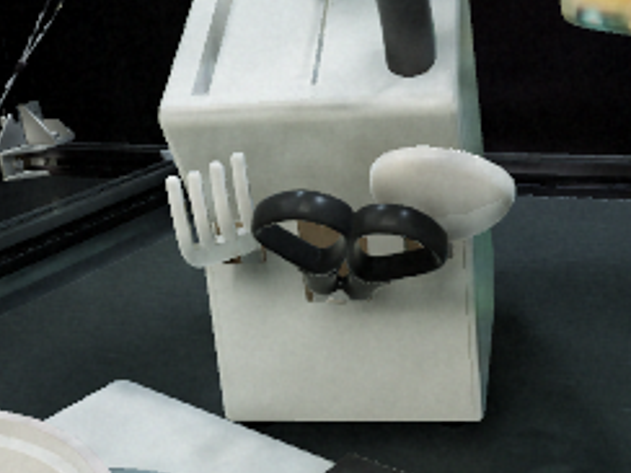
| measured distance the toy spoon at (425, 179) to the toy scissors at (347, 249) (inches) | 1.1 |
| the toy spoon at (425, 179) z distance from camera (inches) | 7.5 |
| the toy knife at (412, 11) camera depth (inches) | 8.0 |
| point (164, 435) depth (from camera) (inches) | 10.4 |
| closest between point (63, 453) and the toy fork at (236, 239) | point (63, 453) |
| front-most of point (332, 337), the toy scissors at (347, 249) | toy scissors at (347, 249) |
| distance between the toy fork at (236, 239) and point (384, 16) (inches) | 2.4 |
| point (290, 104) to the toy knife at (412, 11) dist (inches) | 1.4 |
